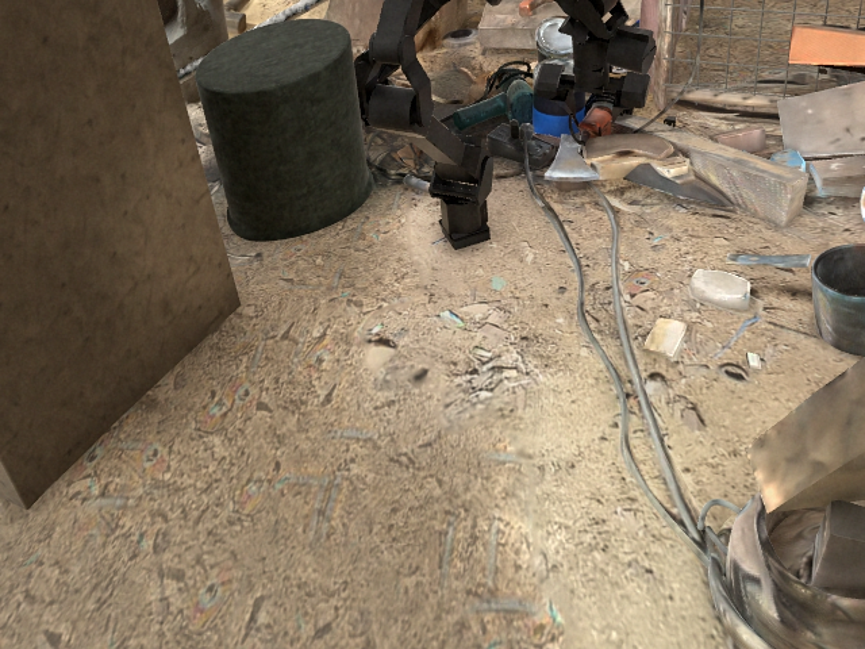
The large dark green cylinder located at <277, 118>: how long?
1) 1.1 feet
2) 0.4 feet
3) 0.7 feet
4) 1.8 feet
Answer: 1
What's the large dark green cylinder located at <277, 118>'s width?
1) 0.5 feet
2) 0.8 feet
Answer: 2
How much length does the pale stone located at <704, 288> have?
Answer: 0.3 feet
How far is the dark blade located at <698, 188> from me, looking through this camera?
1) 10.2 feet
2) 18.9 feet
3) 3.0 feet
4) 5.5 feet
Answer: 4
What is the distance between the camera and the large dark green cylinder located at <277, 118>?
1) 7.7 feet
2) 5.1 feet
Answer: 2
